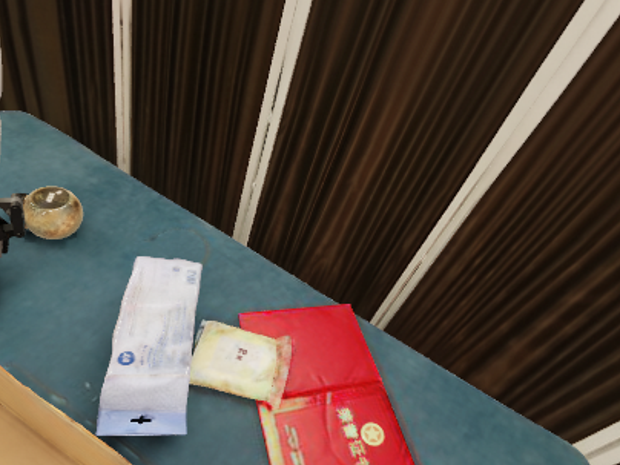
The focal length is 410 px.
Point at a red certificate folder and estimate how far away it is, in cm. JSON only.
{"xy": [332, 379], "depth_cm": 66.6}
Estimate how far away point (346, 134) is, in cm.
95.0
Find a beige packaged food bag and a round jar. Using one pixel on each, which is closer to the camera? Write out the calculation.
Beige packaged food bag: pixel (215, 364), depth ~ 61.1 cm
Round jar: pixel (48, 215), depth ~ 68.0 cm
Depths: 61.1 < 68.0
Answer: beige packaged food bag
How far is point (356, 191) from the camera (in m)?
1.030
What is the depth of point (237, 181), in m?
1.167
